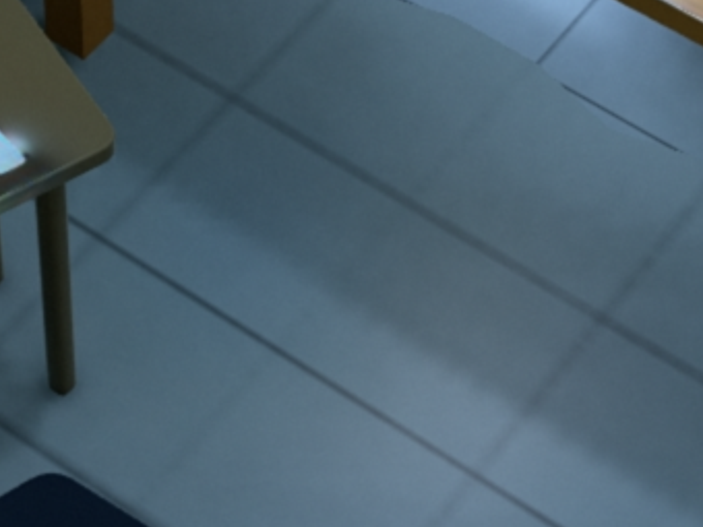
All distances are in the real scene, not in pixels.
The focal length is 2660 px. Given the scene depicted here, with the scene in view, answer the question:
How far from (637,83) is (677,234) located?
9.88 inches

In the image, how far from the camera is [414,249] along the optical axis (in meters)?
3.412

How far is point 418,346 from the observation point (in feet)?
10.913

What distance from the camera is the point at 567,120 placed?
3.546 meters

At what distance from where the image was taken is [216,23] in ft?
11.845

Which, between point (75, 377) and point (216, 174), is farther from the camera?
point (216, 174)

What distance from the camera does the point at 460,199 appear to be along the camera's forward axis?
3.461 m

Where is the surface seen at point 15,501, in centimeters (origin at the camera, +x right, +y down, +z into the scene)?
(-35.9, 25.4, 283.7)

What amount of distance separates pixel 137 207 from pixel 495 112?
500 mm

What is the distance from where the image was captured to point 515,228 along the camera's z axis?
3440 mm

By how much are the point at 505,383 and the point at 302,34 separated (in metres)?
0.609

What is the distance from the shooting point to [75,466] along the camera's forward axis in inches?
125.93

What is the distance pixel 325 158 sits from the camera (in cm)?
348.8

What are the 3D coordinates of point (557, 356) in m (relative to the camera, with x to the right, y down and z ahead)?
(0.256, 0.116, 3.329)

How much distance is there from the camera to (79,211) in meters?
3.416

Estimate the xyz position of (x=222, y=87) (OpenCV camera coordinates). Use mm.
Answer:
(-172, -235, 3547)

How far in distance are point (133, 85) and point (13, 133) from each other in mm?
708

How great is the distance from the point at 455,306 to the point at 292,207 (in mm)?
255

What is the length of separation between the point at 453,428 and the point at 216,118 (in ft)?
1.835

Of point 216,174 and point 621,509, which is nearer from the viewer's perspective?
point 621,509
